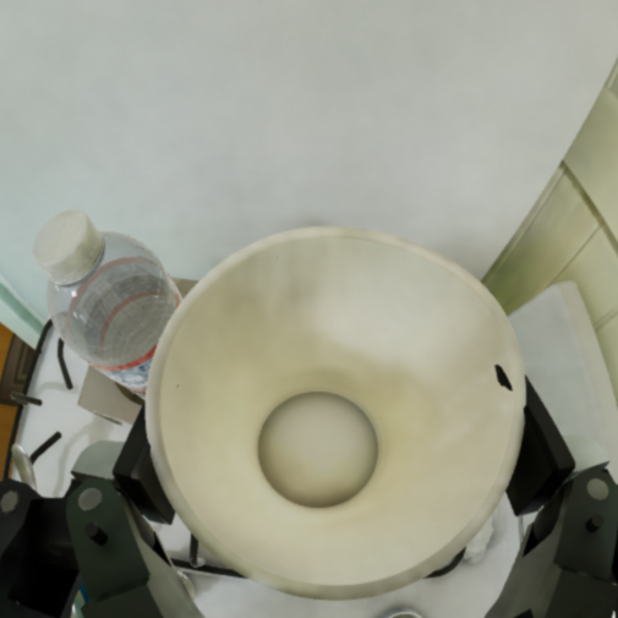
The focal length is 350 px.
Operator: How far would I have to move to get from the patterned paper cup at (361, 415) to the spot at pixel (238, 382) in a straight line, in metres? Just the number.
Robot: 0.077
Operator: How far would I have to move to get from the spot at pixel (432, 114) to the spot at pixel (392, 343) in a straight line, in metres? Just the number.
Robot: 0.182
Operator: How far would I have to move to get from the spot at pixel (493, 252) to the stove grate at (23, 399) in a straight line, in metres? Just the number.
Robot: 0.517
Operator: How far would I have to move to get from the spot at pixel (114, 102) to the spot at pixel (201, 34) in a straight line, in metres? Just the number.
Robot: 0.079
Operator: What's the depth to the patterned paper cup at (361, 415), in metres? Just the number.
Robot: 0.170
